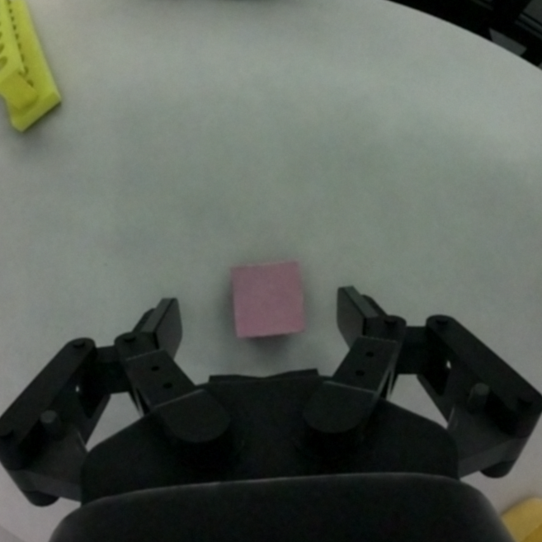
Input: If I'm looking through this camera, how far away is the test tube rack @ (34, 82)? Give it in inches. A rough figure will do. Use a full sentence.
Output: In camera coordinates, the test tube rack @ (34, 82) has a depth of 7 in.
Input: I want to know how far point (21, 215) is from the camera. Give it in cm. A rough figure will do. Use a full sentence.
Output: Point (21, 215) is at a depth of 18 cm.
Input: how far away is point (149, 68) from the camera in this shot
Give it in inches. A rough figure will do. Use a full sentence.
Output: The estimated depth of point (149, 68) from the camera is 8 in.
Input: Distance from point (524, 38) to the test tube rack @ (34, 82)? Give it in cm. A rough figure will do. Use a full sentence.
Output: Measured point to point, the test tube rack @ (34, 82) and point (524, 38) are 58 cm apart.
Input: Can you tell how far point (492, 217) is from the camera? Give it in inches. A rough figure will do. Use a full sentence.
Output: Relative to the camera, point (492, 217) sits at a depth of 8 in.
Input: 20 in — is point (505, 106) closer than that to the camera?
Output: Yes
